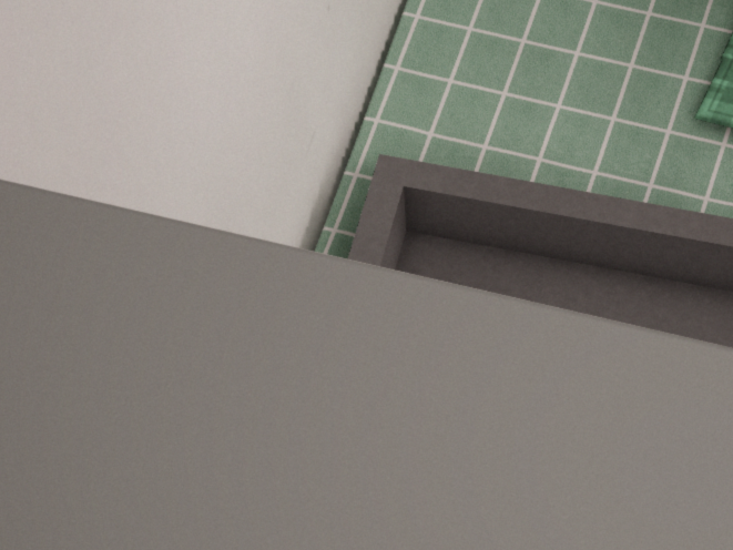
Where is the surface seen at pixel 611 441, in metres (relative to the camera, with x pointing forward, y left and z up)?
(0.899, -0.065, -0.045)

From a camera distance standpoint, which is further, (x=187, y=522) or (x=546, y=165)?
(x=546, y=165)

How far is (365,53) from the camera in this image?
2.312 metres

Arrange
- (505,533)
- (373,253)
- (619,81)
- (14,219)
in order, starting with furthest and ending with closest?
(619,81), (373,253), (14,219), (505,533)

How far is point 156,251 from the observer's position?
939 millimetres

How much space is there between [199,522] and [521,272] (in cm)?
136.0

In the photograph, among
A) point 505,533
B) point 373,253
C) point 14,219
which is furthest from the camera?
point 373,253

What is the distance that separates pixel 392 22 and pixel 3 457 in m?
1.493

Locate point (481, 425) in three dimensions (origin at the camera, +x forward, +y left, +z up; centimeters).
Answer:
(90.4, -3.1, -4.0)

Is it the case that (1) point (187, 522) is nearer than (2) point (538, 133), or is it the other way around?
(1) point (187, 522)

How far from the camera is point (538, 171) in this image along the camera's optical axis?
2.291 meters

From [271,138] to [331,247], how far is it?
0.183 meters

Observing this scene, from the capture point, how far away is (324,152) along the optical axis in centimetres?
225.6

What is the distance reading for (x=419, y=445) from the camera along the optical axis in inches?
35.48

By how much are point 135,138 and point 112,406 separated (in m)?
0.891

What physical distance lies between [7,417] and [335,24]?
1.308 m

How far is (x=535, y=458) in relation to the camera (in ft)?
2.945

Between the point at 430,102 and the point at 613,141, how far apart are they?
0.427 ft

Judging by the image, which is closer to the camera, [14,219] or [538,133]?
[14,219]

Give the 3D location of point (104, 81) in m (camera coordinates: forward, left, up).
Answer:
(1.714, 0.133, 0.099)

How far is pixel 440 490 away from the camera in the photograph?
893 millimetres

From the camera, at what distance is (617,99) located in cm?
232.3

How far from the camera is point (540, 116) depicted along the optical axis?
231.6cm
